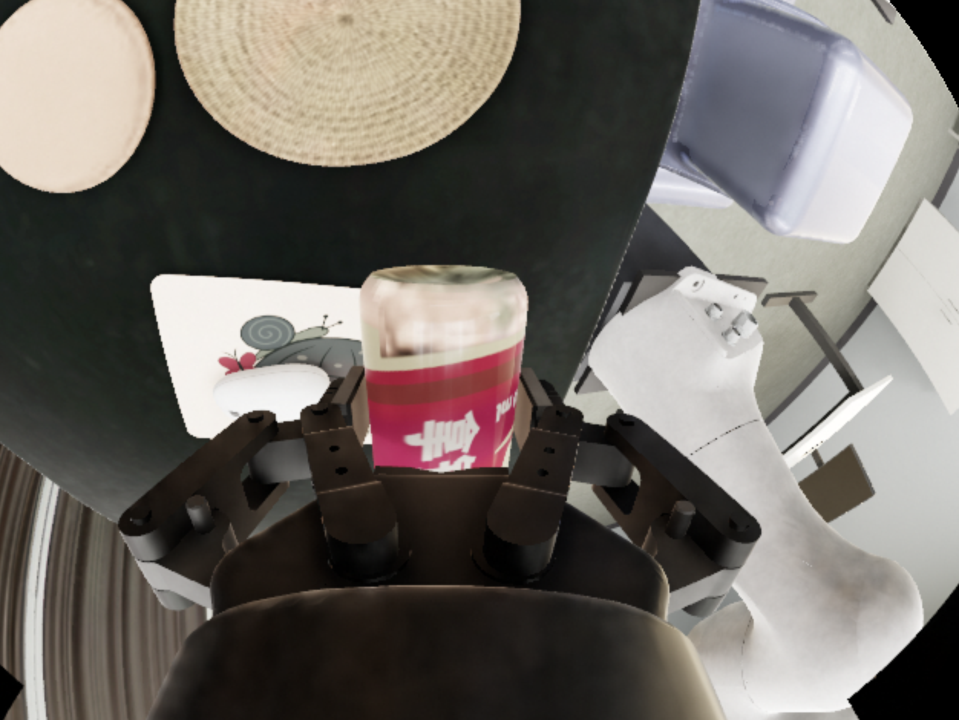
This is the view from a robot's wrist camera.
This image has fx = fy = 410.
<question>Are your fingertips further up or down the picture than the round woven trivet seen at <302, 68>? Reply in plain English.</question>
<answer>The fingertips are further down in the picture.</answer>
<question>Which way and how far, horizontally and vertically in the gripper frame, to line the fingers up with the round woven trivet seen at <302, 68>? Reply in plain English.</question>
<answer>Shift 0.063 m to the left and 0.141 m up.</answer>
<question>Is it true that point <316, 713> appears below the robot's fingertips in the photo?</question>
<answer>Yes.</answer>
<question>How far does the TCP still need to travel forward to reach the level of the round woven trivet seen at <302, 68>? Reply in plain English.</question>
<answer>It's 0.036 m.</answer>
